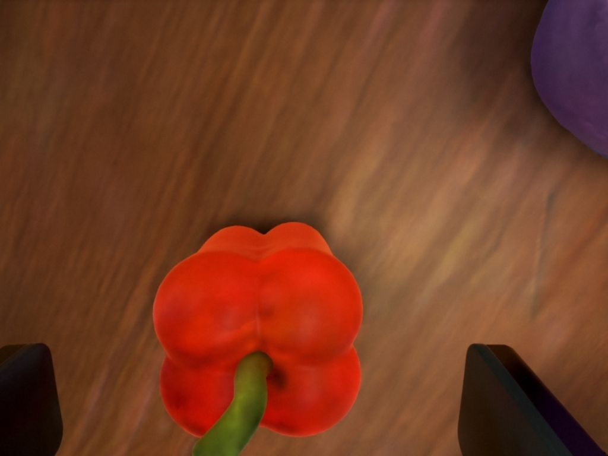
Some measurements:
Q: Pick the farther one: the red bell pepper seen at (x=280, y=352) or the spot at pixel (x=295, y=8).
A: spot at pixel (x=295, y=8)
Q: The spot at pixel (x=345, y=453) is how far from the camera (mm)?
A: 155
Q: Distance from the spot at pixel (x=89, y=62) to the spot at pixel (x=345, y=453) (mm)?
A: 159
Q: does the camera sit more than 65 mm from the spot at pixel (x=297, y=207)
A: Yes.
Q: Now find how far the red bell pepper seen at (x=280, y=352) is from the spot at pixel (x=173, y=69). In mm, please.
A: 89
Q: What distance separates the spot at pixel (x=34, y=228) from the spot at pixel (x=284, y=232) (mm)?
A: 85
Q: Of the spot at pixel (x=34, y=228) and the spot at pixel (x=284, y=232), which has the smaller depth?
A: spot at pixel (x=284, y=232)
